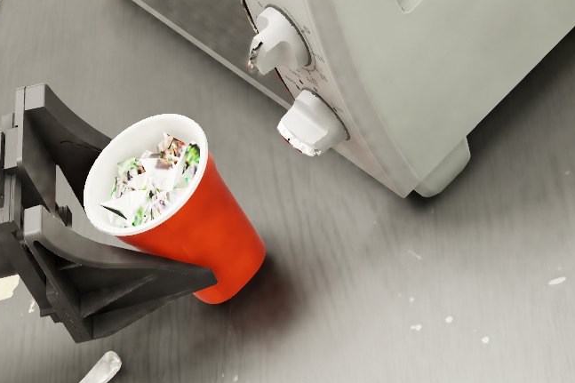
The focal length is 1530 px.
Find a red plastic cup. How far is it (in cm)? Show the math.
Pixel: (213, 228)
Opposite edges: (105, 147), (264, 256)
Apparent size = √((264 - 105)² + (256 - 147)²) = 193 px
Real size ≈ 11.1 cm
Depth = focal length · real size / apparent size = 1530 · 11.1 / 193 = 88.0 cm
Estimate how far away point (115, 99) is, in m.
1.056
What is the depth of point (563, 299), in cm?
77.9
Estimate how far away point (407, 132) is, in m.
0.810
